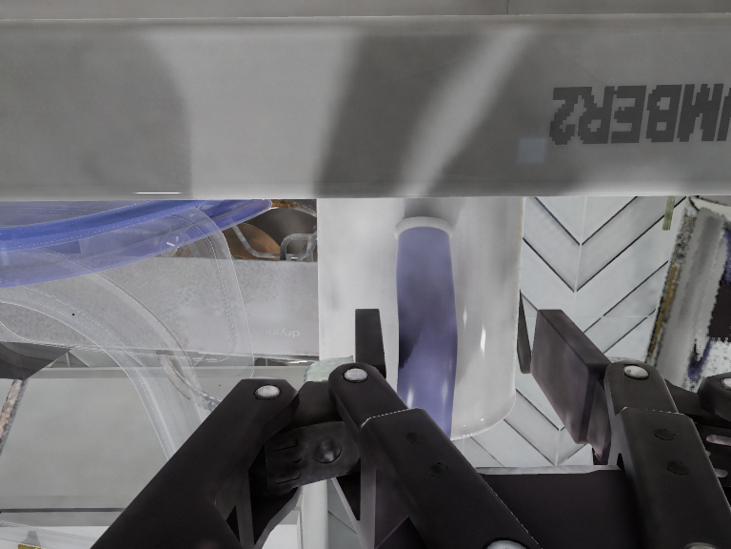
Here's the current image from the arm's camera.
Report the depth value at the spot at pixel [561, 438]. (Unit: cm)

The spot at pixel [561, 438] sits about 88.8 cm away.

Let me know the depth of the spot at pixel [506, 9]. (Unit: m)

It's roughly 0.146 m from the lens.

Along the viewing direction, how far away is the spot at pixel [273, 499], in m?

That's 0.117 m.

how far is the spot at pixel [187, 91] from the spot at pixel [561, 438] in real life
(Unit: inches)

roughly 35.2 in

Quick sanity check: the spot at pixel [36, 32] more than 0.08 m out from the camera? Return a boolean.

True

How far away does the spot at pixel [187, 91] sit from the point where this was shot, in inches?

Maybe 4.7 in.

